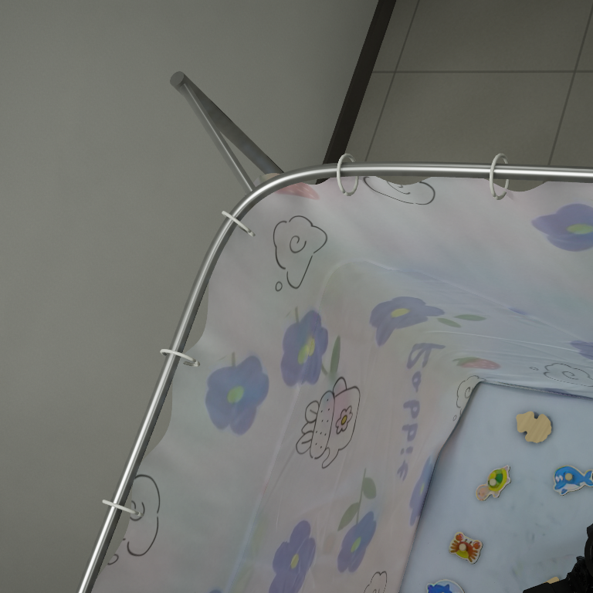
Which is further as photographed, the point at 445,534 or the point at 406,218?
the point at 445,534

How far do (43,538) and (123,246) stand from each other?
0.724 meters

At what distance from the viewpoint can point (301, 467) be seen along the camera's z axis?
55.02 inches

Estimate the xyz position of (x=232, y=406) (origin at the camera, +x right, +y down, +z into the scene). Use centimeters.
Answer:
(-7.8, 13.5, 125.2)

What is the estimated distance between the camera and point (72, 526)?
2.496 meters

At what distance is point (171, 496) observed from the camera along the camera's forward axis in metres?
1.187

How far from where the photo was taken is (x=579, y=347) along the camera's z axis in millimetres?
1545

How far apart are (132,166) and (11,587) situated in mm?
1037

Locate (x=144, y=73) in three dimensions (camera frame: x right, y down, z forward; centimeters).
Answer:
(-37.3, -54.8, 251.4)

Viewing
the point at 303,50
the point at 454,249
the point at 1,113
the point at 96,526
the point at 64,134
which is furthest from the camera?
the point at 303,50

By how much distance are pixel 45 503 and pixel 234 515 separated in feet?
4.133

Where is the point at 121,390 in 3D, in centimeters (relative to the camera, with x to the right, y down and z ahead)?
(-44.2, 23.7, 258.2)

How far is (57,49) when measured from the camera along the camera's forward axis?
2.279 m

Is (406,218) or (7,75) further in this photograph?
(7,75)

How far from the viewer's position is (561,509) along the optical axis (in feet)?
5.782

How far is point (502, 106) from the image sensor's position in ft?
10.050

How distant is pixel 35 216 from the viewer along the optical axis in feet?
7.492

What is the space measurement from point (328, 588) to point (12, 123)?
123.5 centimetres

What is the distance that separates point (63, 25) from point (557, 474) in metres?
1.429

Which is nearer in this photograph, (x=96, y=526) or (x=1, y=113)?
(x=1, y=113)

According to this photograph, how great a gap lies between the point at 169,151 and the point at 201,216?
0.219 meters

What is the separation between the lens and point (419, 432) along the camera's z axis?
1748 millimetres

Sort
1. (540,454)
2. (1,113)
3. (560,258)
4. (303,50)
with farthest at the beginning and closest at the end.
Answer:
(303,50) → (1,113) → (540,454) → (560,258)
